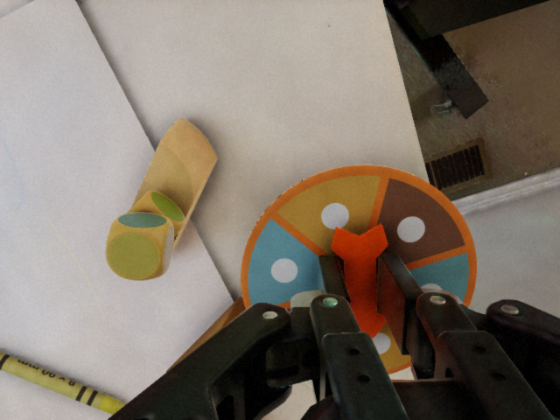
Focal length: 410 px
* **required jaw opening for the colour die at (127,244):** 1.0 inches.
* **nearer to lens (the colour die at (127,244) / the yellow crayon at (108,407)):** The colour die.
